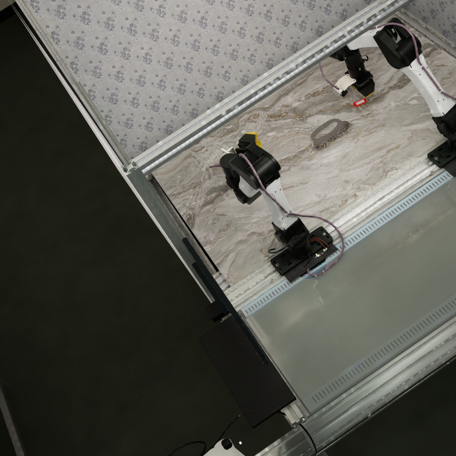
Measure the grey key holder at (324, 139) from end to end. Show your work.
True size: about 14.0 cm
Endpoints: (313, 143), (345, 121)
Size in pixels = sqrt((345 - 313)^2 + (143 - 121)^2) = 39 px
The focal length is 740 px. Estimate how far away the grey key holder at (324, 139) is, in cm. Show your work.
Depth = focal length * true size / size in pixels = 740 * 14.0 / 39 = 265.6 cm
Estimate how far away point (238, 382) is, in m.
1.655
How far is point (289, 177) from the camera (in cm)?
250.0
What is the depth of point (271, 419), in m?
2.867
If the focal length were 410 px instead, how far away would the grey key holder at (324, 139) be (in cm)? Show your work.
Depth = focal length * true size / size in pixels = 410 * 14.0 / 39 = 147.2 cm
